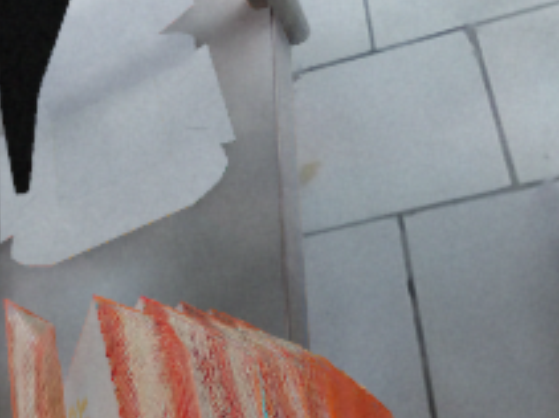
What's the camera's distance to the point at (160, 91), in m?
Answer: About 0.498m.
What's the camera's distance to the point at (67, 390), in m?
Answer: About 0.257m.
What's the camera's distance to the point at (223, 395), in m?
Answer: About 0.201m.
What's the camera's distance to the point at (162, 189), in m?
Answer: About 0.442m.
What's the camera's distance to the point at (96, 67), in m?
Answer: About 0.539m.
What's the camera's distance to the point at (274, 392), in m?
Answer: About 0.220m.
